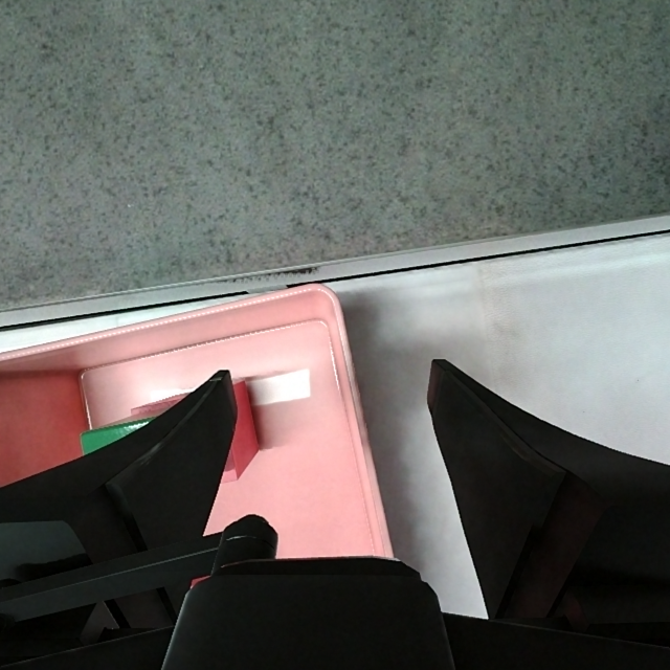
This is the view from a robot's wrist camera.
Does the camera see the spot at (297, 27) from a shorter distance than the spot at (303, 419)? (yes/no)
Yes

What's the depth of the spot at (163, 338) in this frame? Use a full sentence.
The scene depth at the spot at (163, 338) is 229mm.

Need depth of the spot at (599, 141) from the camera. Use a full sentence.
Relative to the camera, the spot at (599, 141) sits at a depth of 197mm.

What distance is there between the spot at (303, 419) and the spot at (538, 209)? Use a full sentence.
The real-world distance between the spot at (303, 419) and the spot at (538, 209) is approximately 218mm.

